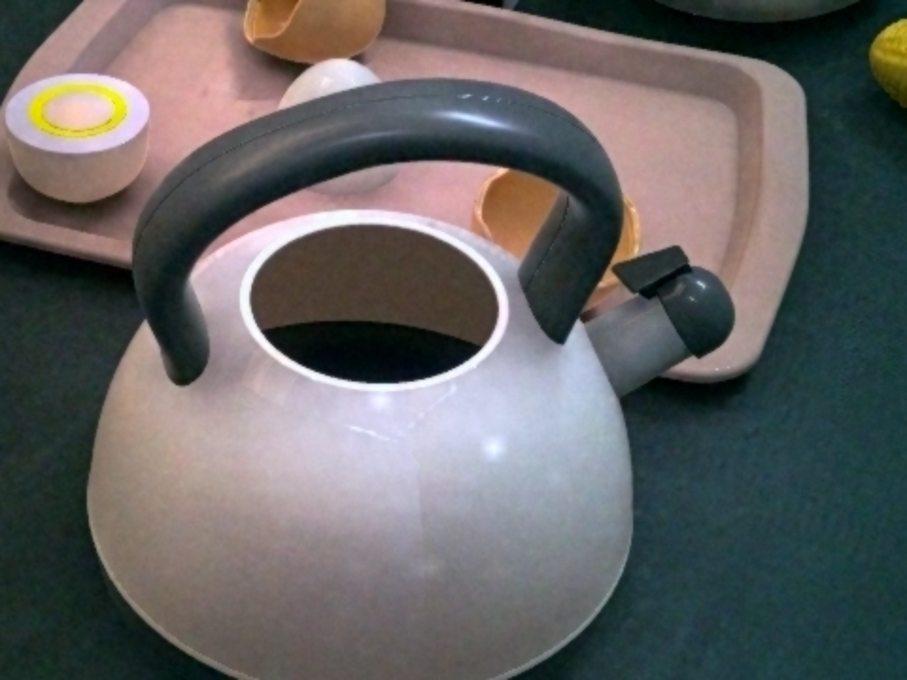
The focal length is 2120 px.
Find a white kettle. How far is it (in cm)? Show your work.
Pixel: (280, 476)
Endpoints: (113, 378), (653, 378)
Span in the image = 653 - 113 = 540 px
Real span ≈ 11.9 cm
Depth = focal length · real span / span in the image = 2120 · 11.9 / 540 = 46.7 cm
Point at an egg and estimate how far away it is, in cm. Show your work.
Pixel: (102, 144)
Endpoints: (7, 137), (149, 137)
Span in the image = 149 - 7 = 142 px
Real span ≈ 3.8 cm
Depth = focal length · real span / span in the image = 2120 · 3.8 / 142 = 56.7 cm
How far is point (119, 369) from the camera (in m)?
0.474
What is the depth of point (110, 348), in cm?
54.4
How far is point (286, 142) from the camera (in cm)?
41.5
